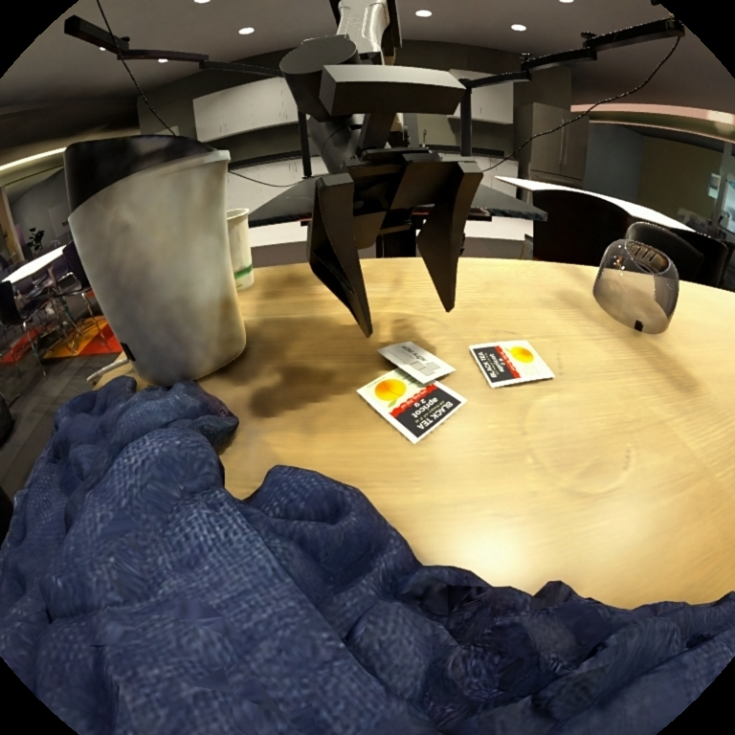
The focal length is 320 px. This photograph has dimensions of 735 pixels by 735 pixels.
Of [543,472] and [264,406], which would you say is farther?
[264,406]

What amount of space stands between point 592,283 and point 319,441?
46.8cm

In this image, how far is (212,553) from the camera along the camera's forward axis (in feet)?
0.329

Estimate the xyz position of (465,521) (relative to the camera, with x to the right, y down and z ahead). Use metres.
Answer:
(0.055, 0.086, 0.161)

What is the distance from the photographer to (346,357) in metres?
0.285

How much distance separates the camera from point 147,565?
87 millimetres

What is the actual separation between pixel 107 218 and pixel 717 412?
1.837ft

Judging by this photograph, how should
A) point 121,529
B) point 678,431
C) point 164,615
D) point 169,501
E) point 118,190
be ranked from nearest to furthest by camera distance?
1. point 164,615
2. point 121,529
3. point 169,501
4. point 118,190
5. point 678,431

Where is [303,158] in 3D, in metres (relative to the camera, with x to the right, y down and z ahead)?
(-0.251, -0.826, 1.071)

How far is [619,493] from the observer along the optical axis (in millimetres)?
155

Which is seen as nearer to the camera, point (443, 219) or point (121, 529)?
point (121, 529)

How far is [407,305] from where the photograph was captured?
1.165 feet

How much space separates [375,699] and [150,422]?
0.208m

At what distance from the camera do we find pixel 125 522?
9.4cm

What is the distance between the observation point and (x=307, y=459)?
0.201 meters

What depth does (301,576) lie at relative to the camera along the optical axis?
109mm

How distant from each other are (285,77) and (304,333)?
0.237 metres
